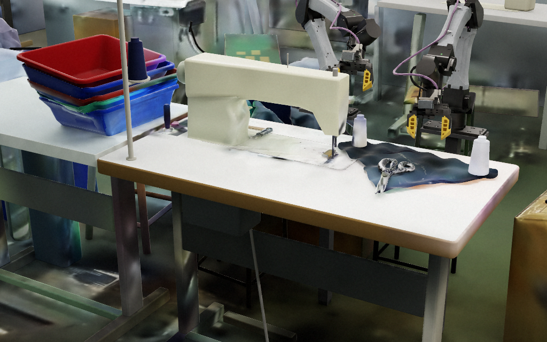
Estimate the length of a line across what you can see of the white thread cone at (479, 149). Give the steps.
Real size ~ 11.5 cm
Endpoints: (478, 175), (481, 135)
Size in pixels = sqrt((481 - 478)**2 + (175 - 135)**2) = 40 px
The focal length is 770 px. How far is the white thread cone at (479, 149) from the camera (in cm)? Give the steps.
Depth = focal length * real size / size in pixels = 770 * 11.5 / 40 = 221.4 cm
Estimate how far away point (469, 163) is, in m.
2.23
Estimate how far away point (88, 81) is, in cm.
237.2
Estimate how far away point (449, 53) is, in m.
2.27
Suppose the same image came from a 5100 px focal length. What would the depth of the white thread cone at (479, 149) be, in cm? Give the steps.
Depth = focal length * real size / size in pixels = 5100 * 11.5 / 40 = 1466.2 cm
